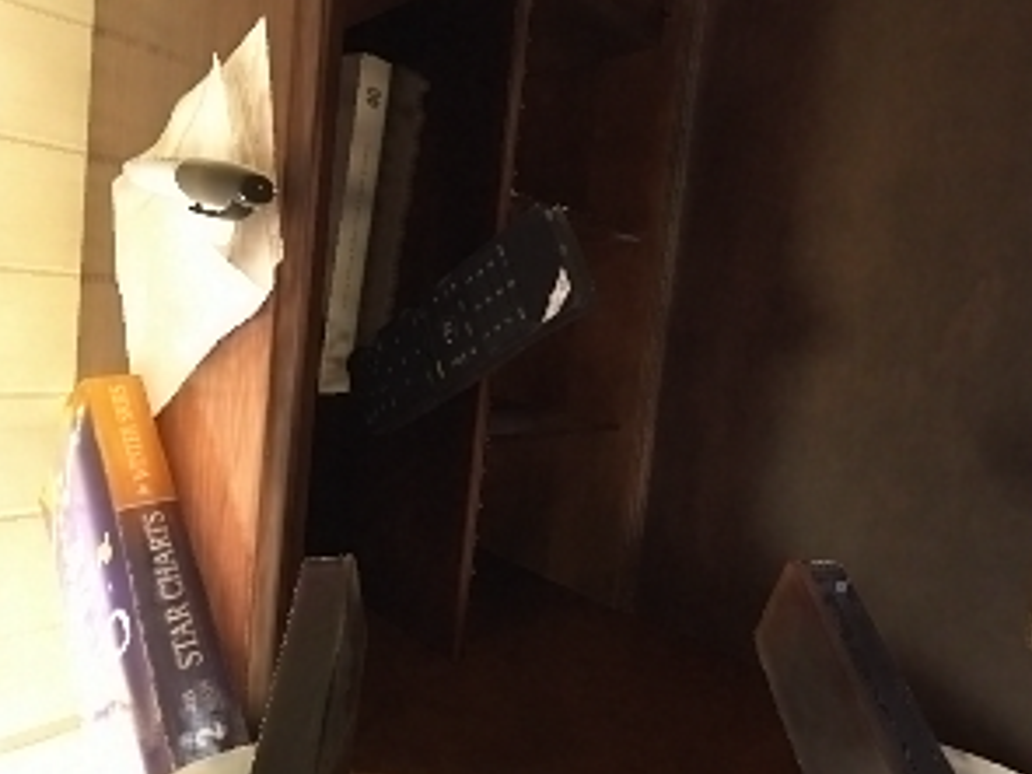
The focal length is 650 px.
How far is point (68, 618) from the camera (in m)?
0.335
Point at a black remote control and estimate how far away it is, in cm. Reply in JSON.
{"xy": [543, 271], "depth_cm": 26.8}
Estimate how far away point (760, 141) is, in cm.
36.5
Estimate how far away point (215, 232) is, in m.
0.271
